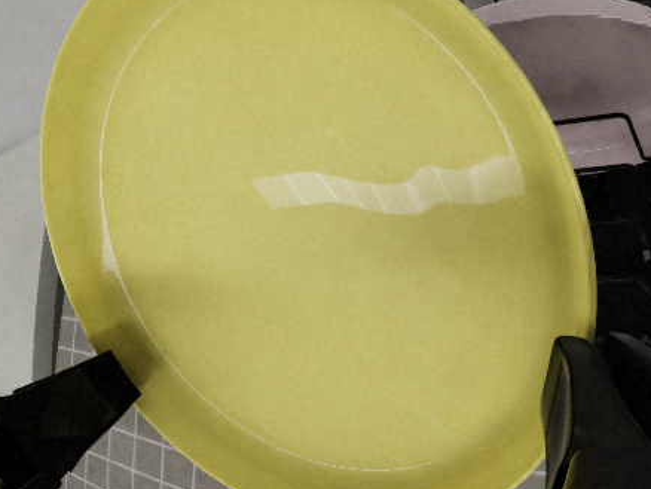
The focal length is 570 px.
what's the gap in depth from the yellow plate at (201, 186) to point (604, 109)
13.0 cm.
How far away does point (138, 14) sit from the point where this was shot?
15.5 cm.
Camera-to-point (461, 281) range?
13.7 cm.
Taking 16 cm as the threshold, is point (421, 138) beyond it from the camera?
No.
Farther one, point (390, 413) or point (515, 354)?
Point (390, 413).
